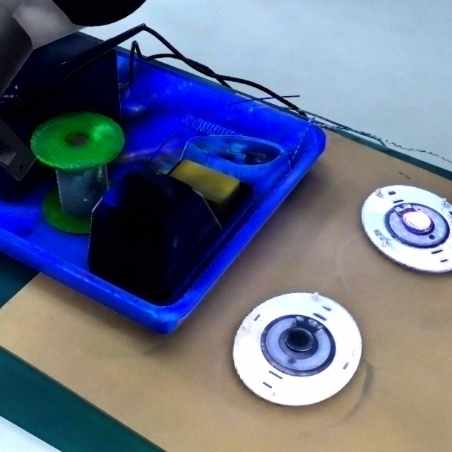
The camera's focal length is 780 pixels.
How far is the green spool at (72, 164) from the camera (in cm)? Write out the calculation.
True span ≈ 8.5 cm
Edges: (59, 231), (83, 111)
Span in the image = √((83 - 59)² + (231 - 111)²) = 122 px
Depth = focal length · true span / span in the image = 780 · 8.5 / 122 = 54.3 cm
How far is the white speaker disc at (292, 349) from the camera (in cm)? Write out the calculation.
True span ≈ 8.0 cm
Edges: (233, 351), (361, 347)
Span in the image = √((361 - 233)² + (351 - 347)²) = 128 px
Depth = focal length · true span / span in the image = 780 · 8.0 / 128 = 48.8 cm
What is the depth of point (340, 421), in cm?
45.0
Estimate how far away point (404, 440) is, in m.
0.443
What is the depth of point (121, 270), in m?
0.486
